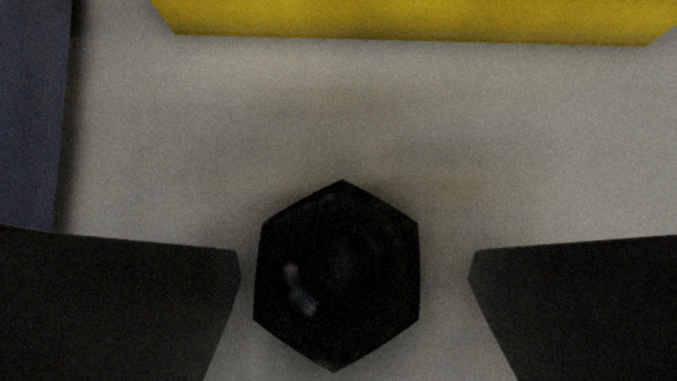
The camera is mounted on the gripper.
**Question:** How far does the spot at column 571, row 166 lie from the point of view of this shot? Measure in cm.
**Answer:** Somewhere near 12.0cm.

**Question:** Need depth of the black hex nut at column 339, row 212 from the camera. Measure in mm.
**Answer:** Approximately 94mm.

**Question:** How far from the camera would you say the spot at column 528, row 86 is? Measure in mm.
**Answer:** 126mm, roughly.

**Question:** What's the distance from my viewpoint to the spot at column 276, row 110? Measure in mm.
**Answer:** About 124mm.

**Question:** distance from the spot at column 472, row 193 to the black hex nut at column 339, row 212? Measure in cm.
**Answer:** The distance is about 5.3cm.

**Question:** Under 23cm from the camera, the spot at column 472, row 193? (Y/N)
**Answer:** Y

